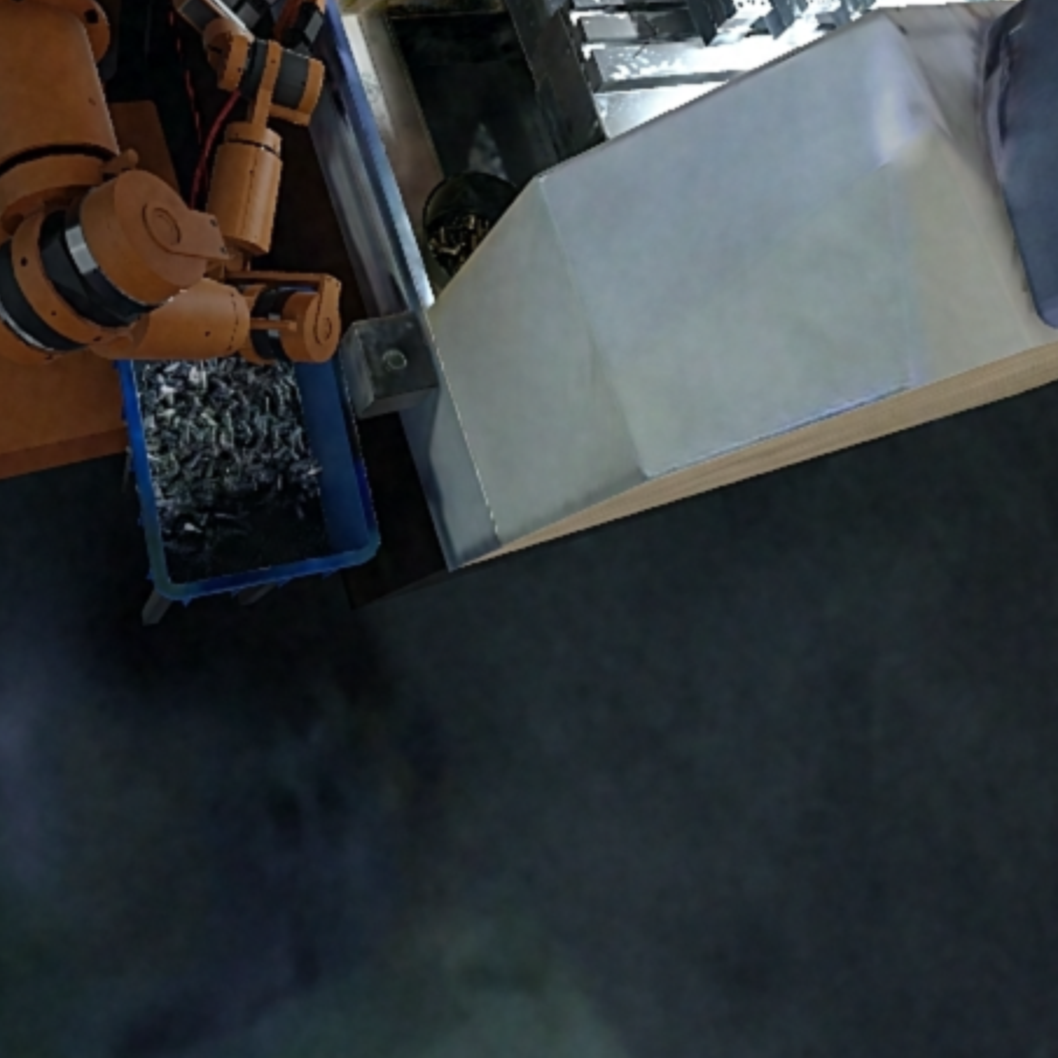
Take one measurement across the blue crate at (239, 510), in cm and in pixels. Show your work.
Actual size ≈ 26.8 cm
Edges: (135, 484), (359, 445)
Size in pixels = √((359 − 135)² + (484 − 445)²) = 227 px
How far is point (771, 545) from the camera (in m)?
2.346
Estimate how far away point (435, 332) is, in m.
1.271
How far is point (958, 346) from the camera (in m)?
0.825
